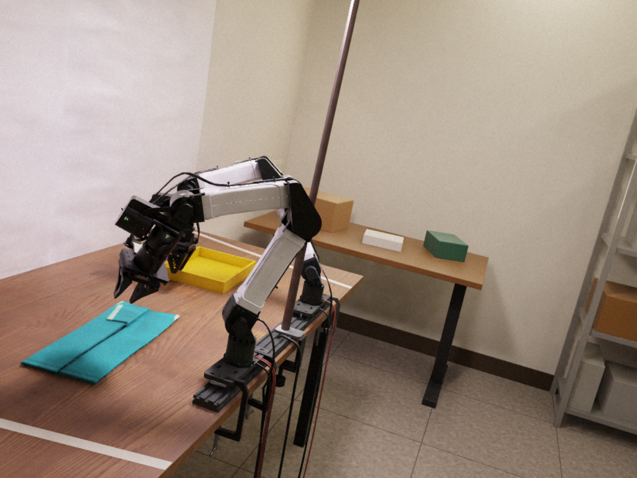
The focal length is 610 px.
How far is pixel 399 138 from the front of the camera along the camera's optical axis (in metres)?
3.47

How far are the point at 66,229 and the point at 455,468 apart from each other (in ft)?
5.87

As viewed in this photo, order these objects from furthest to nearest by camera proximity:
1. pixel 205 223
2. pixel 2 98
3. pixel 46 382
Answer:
pixel 205 223 → pixel 2 98 → pixel 46 382

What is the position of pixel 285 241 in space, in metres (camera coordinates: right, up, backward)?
(-0.071, -0.006, -1.296)

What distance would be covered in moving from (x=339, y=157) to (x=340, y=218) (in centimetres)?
51.3

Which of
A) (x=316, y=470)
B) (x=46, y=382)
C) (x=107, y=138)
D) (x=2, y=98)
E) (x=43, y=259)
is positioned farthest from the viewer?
(x=316, y=470)

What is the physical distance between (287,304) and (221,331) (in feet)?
0.62

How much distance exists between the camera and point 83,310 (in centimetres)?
158.6

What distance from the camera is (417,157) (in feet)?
11.33

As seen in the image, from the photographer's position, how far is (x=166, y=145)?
7.619 ft

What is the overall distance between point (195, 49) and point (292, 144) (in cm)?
136.3

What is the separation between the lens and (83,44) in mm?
1774

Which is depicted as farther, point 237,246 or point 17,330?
point 237,246

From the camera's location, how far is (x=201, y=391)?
1272 millimetres

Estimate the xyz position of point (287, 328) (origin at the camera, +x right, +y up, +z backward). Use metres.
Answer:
(-0.084, -0.239, -1.636)

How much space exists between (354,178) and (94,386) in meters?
2.52

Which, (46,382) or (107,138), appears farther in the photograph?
(107,138)

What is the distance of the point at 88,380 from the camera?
1251 mm

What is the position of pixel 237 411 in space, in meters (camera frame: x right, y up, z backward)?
(-0.352, -0.745, -2.646)

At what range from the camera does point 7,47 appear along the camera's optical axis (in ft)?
4.99

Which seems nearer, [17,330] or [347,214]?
[17,330]

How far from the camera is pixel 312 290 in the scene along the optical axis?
1.80 m

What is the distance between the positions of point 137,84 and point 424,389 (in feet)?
6.82
